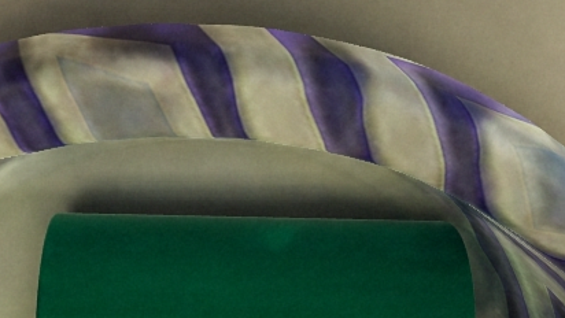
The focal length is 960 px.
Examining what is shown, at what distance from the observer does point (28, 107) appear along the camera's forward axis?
0.317 ft

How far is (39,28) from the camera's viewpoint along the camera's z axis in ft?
0.439

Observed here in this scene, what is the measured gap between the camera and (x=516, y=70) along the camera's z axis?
0.463ft

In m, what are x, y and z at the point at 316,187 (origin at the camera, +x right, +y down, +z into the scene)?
(0.005, 0.004, 0.148)

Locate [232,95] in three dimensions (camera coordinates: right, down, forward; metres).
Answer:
(-0.005, -0.006, 0.097)

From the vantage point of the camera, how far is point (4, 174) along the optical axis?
0.138 metres

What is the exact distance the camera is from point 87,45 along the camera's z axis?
0.097 m

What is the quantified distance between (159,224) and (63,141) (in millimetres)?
40

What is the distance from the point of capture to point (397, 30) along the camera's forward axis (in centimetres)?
13.7

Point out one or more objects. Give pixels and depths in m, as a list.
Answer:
- green cylinder (335,281): 0.133 m

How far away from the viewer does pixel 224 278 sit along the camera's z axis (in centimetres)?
13.2

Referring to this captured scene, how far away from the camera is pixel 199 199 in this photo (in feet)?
0.489

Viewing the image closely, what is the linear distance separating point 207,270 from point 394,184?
3.2cm

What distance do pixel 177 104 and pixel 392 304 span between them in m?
0.051
